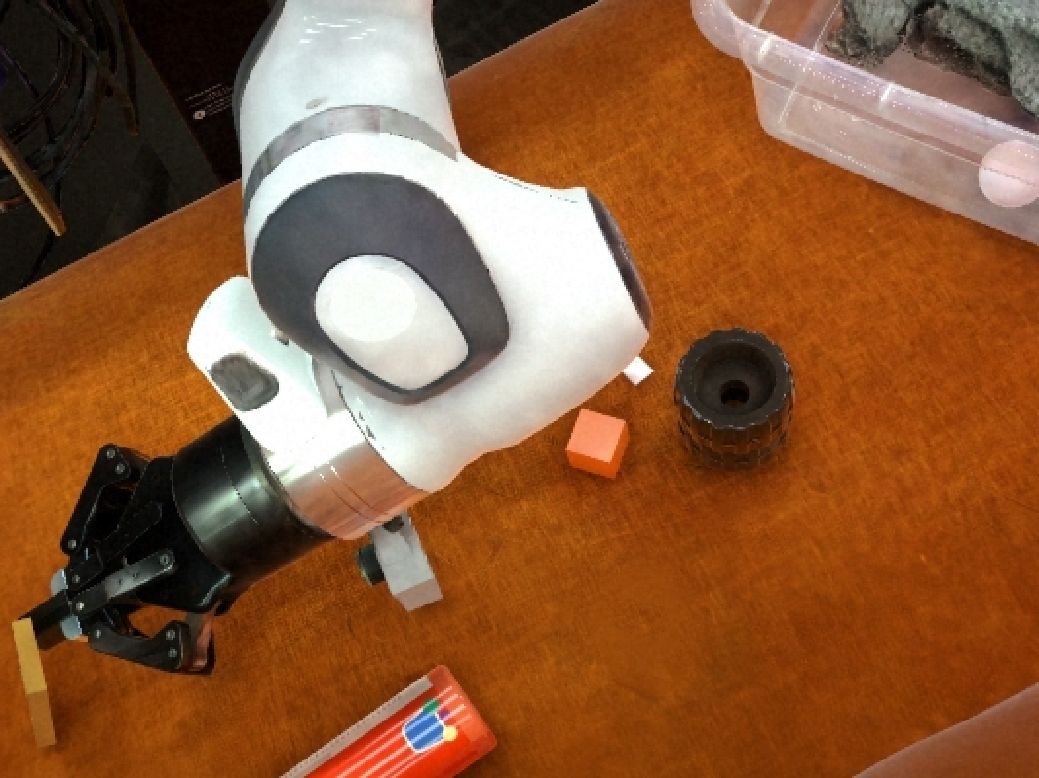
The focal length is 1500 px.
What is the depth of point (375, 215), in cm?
56.4
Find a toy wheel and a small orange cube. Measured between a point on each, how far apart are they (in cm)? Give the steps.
Toy wheel: at (702, 412), depth ≈ 74.9 cm
Small orange cube: at (587, 439), depth ≈ 79.5 cm
Offset across the image ≈ 5.4 cm
Depth offset = 79.5 - 74.9 = 4.6 cm
Straight-line distance = √(offset across the image² + depth offset²) = √(5.4² + 4.6²) = 7.1 cm
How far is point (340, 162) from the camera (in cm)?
57.1
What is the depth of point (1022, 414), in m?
0.779
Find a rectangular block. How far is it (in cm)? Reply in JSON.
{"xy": [39, 695], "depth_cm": 72.8}
